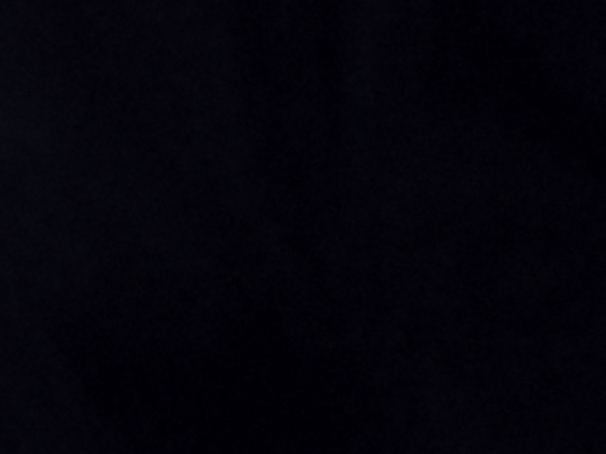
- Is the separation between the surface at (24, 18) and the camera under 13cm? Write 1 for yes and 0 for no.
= 0
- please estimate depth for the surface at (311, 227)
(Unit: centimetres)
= 15.9
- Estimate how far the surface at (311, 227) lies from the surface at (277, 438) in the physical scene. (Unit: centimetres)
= 3.1
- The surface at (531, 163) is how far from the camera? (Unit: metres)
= 0.177
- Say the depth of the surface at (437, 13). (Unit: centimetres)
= 16.6
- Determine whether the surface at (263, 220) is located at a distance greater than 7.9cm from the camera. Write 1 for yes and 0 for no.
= 1
